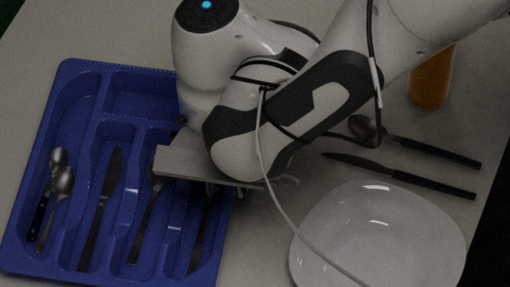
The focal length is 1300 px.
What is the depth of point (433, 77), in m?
1.758
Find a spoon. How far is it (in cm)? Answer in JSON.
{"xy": [159, 182], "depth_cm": 176.7}
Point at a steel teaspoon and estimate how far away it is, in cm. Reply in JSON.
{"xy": [60, 182], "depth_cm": 176.7}
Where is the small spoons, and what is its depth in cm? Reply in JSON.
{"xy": [59, 157], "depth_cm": 179.3}
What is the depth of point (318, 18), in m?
1.921
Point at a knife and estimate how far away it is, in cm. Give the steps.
Position in the image: (432, 186)
Endpoints: (328, 152), (475, 198)
Size in pixels = √((475 - 328)² + (198 - 152)²) = 154 px
Real size ≈ 20.8 cm
Depth = focal length · real size / size in pixels = 1300 · 20.8 / 154 = 175.6 cm
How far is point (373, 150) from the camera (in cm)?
178.7
